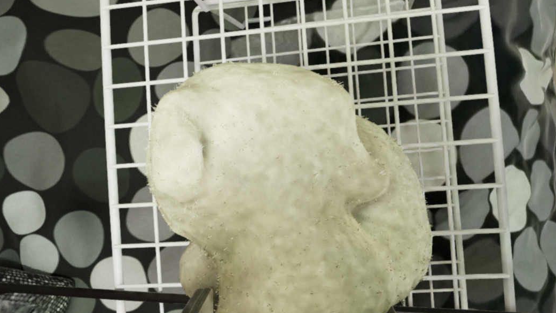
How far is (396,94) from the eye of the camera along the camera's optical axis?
327 mm

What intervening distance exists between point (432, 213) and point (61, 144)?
49.4cm

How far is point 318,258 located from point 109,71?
25.9cm

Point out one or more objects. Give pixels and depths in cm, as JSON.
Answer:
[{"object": "white toy", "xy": [316, 239], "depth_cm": 15.9}, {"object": "wire shelf", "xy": [496, 115], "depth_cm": 31.5}]

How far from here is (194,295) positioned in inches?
7.34

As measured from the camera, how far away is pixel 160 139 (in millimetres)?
146

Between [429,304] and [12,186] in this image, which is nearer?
[429,304]

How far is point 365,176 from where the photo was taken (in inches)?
6.86

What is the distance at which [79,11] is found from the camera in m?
0.734

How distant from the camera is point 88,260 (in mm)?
728

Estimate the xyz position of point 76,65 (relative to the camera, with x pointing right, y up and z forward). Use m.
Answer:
(-0.268, 0.121, 0.724)

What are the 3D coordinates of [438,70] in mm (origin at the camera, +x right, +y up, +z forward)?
(98, 52, 323)

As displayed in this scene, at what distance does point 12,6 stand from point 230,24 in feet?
0.934

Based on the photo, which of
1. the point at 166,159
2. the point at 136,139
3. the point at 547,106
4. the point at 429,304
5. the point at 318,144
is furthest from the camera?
the point at 547,106

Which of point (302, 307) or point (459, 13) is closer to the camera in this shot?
point (302, 307)

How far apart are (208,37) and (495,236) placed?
0.480m

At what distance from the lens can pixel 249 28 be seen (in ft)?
2.387

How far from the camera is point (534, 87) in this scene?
748 millimetres
